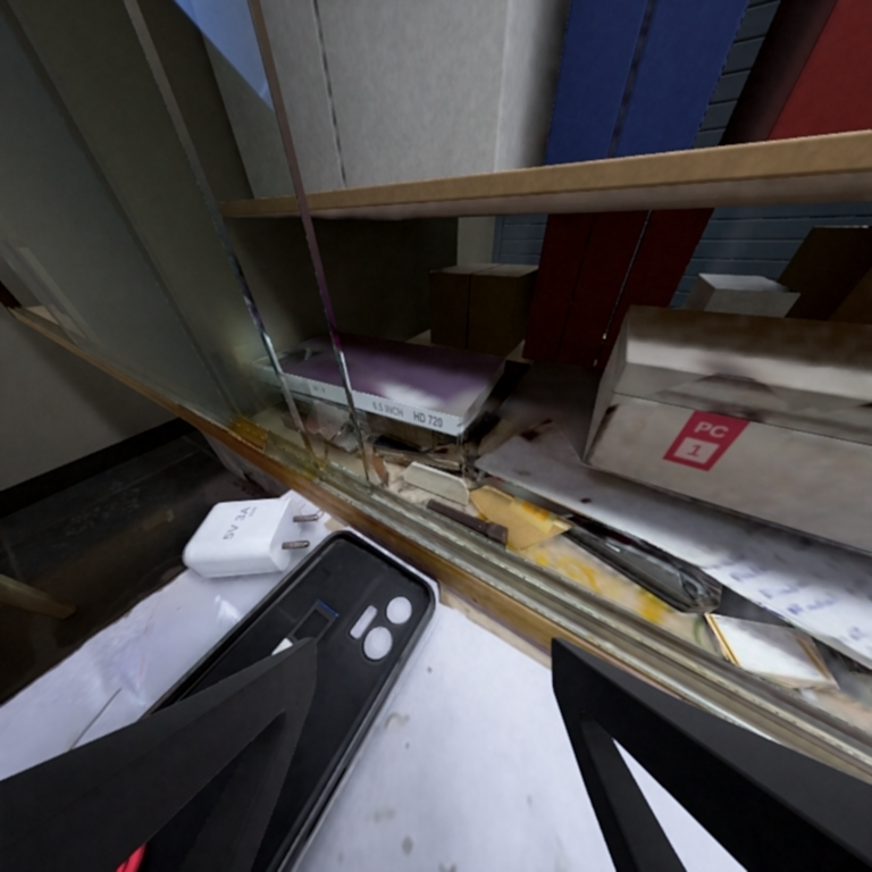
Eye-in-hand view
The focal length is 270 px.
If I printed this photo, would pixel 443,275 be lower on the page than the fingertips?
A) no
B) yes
A
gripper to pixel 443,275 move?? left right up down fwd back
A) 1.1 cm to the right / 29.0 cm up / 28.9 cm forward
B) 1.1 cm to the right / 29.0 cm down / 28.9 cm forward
A
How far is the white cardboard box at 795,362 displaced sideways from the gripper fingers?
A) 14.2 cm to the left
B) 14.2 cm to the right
B
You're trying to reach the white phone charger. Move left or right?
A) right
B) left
B
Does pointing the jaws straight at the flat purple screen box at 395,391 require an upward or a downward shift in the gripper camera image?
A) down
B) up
B
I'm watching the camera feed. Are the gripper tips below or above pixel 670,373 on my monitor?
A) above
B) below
B
